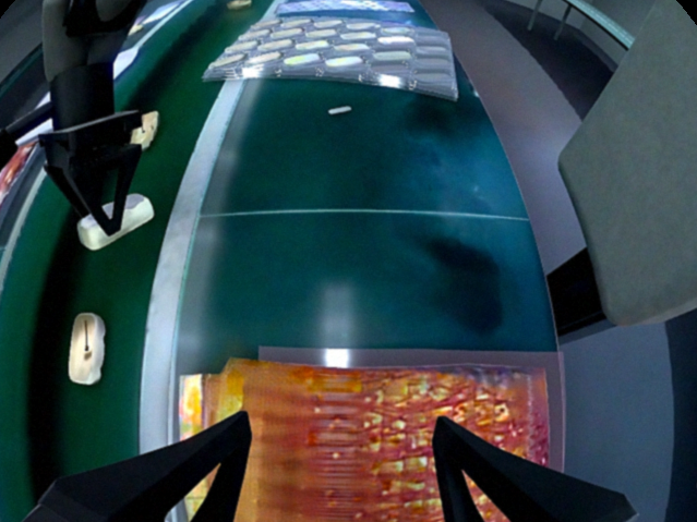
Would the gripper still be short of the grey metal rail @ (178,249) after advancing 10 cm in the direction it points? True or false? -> true
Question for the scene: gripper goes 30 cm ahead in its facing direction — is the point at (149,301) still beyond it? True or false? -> false
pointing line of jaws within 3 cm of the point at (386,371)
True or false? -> false
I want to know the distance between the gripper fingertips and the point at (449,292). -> 20.8 cm from the fingertips.
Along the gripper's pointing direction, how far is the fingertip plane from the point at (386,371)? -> It's 12.7 cm.
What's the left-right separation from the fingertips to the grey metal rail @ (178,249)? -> Probably 18.4 cm left.
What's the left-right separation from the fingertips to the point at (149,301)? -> Maybe 20.7 cm left.
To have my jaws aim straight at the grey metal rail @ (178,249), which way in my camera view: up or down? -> Up, as the camera sees it.
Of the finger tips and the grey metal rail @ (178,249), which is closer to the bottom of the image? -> The finger tips are closer to the bottom edge than the grey metal rail @ (178,249).
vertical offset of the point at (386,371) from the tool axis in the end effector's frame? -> It's 5.3 cm down in the gripper's frame.
